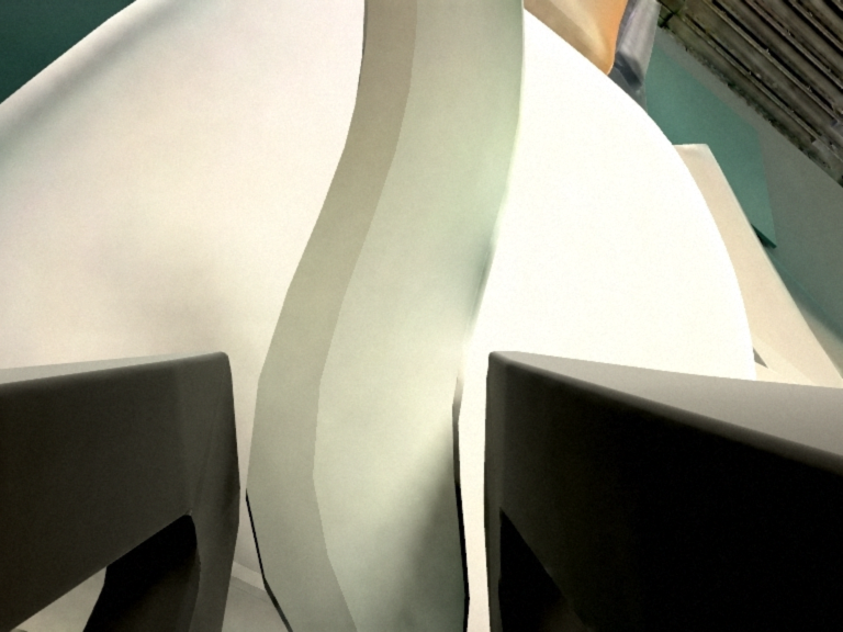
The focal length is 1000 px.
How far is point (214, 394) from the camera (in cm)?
7.0
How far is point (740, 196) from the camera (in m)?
0.74
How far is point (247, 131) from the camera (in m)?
0.18
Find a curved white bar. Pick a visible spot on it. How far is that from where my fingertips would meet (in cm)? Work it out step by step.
Where the fingertips would meet: pixel (361, 431), depth ≈ 7.9 cm
Curved white bar: pixel (367, 305), depth ≈ 7.8 cm
Forward = object depth - fingertip depth = 7.8 - 7.9 = -0.1 cm
Right of the fingertips ≈ 0.1 cm
Down from the fingertips ≈ -1.0 cm
Distance = sqrt(forward^2 + right^2 + down^2) = sqrt((-0.1)^2 + 0.1^2 + (-1.0)^2) = 1.0 cm
